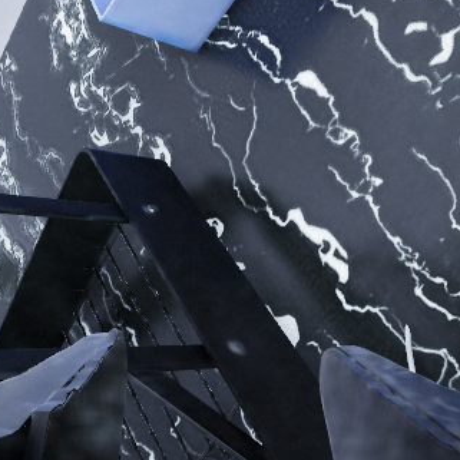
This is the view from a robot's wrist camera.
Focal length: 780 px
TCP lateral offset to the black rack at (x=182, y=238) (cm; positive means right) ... -1.6
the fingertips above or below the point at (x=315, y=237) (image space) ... below
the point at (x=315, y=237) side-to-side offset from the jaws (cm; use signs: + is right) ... 5.1
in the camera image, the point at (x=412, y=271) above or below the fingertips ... above
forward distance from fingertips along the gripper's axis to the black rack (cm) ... 20.1
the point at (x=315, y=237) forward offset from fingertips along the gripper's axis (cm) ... 19.9
